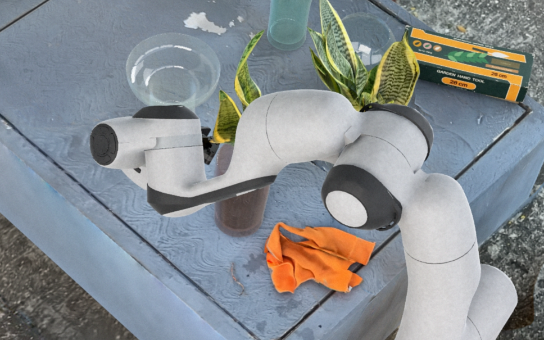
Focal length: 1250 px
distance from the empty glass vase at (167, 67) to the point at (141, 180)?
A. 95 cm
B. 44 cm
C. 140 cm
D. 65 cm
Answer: B.
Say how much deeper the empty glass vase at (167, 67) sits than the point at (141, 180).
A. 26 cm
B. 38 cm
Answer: B.
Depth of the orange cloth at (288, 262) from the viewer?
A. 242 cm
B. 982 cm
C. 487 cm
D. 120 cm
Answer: A.
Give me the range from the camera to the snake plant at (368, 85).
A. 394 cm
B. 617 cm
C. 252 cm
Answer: C.
